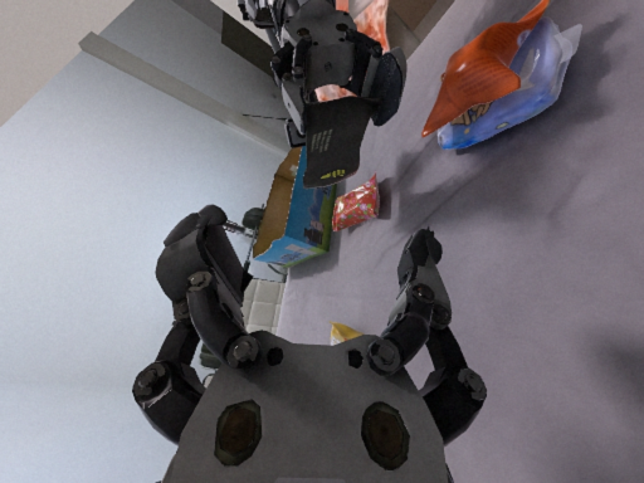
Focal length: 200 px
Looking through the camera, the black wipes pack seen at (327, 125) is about 0.198 metres away.
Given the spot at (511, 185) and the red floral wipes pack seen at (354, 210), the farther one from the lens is the red floral wipes pack seen at (354, 210).
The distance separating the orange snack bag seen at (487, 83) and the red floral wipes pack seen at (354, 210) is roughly 0.213 metres.
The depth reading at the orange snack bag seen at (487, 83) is 0.163 metres.
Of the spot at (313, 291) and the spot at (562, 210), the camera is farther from the spot at (313, 291).
